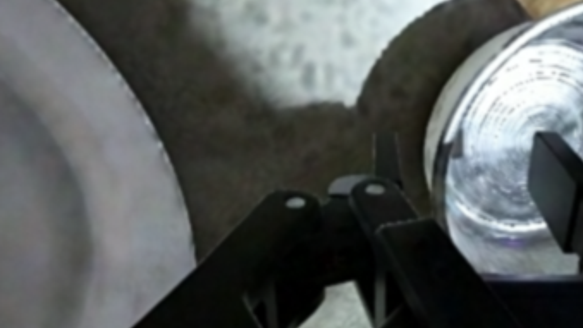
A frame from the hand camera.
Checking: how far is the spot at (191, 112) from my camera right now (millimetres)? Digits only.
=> 185
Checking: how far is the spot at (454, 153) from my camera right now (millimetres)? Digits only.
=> 194
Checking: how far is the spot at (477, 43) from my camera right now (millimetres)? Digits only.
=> 182
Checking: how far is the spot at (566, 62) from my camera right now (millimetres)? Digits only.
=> 184
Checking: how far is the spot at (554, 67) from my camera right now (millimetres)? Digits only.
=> 185
